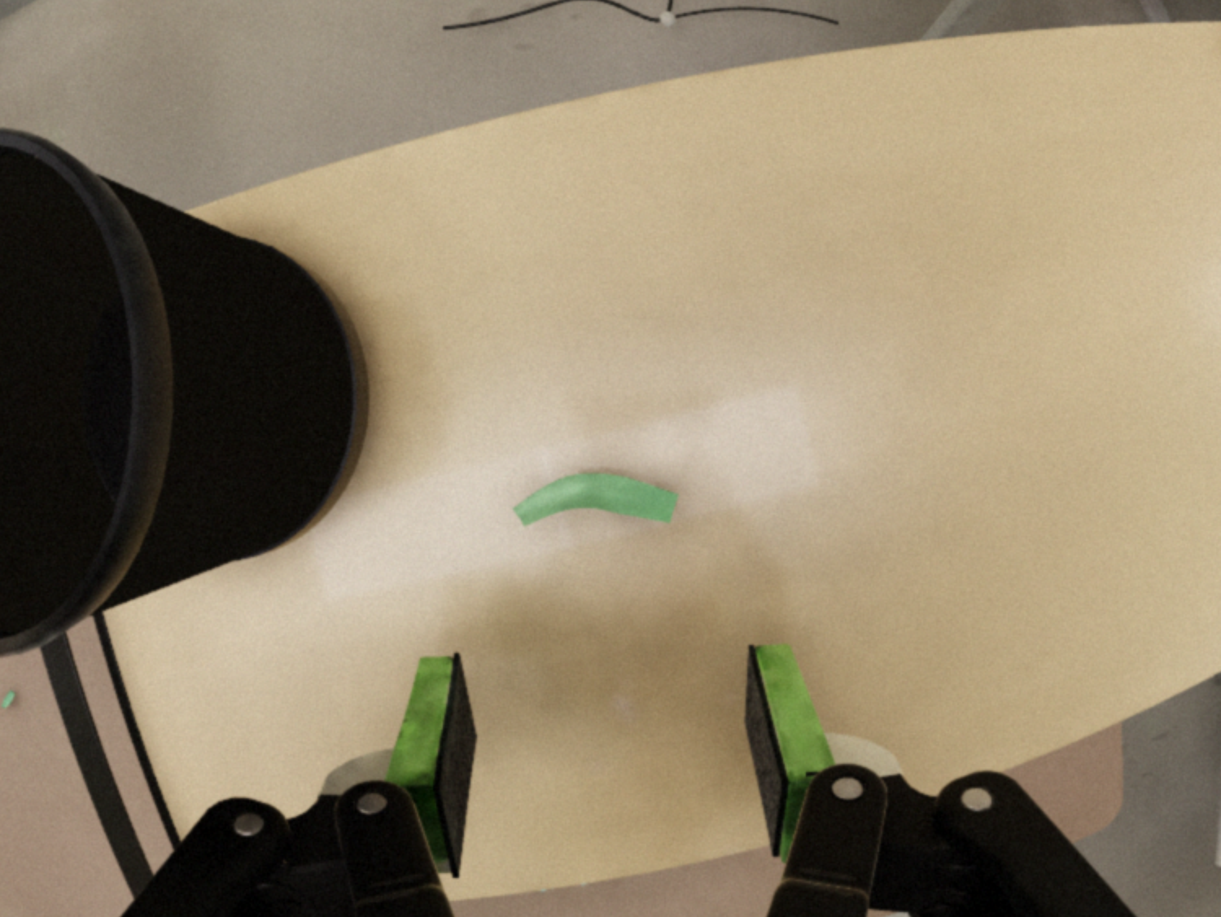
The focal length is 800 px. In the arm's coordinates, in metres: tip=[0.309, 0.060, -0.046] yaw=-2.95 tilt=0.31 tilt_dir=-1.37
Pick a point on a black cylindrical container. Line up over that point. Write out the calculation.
Black cylindrical container: pixel (103, 396)
Going straight down, the gripper lands at: (609, 636)
Error right in the picture ≈ -0.127 m
Error up in the picture ≈ 0.062 m
Picture right, in the arm's axes = (cos(yaw), sin(yaw)) = (cos(-2.95), sin(-2.95)) = (-0.982, -0.190)
Picture up, in the arm's axes = (-sin(yaw), cos(yaw)) = (0.190, -0.982)
Move = error right · picture right + error up · picture up = -0.127 · (-0.982, -0.190) + 0.062 · (0.190, -0.982) = (0.136, -0.037) m
Target = tip + move = (0.309, 0.060) + (0.136, -0.037) = (0.445, 0.023) m
Length of the move = √(0.136² + (-0.037)²) = 0.141 m
Lined up already (within 0.02 m)? 0.141 ≥ 0.02, so no
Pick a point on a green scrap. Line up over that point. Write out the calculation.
Green scrap: pixel (575, 495)
Going straight down, the gripper lands at: (609, 636)
Error right in the picture ≈ -0.006 m
Error up in the picture ≈ 0.035 m
Picture right, in the arm's axes = (cos(yaw), sin(yaw)) = (cos(-2.95), sin(-2.95)) = (-0.982, -0.190)
Picture up, in the arm's axes = (-sin(yaw), cos(yaw)) = (0.190, -0.982)
Move = error right · picture right + error up · picture up = -0.006 · (-0.982, -0.190) + 0.035 · (0.190, -0.982) = (0.013, -0.033) m
Target = tip + move = (0.309, 0.060) + (0.013, -0.033) = (0.322, 0.027) m
Length of the move = √(0.013² + (-0.033)²) = 0.035 m
Lined up already (within 0.02 m)? 0.035 ≥ 0.02, so no
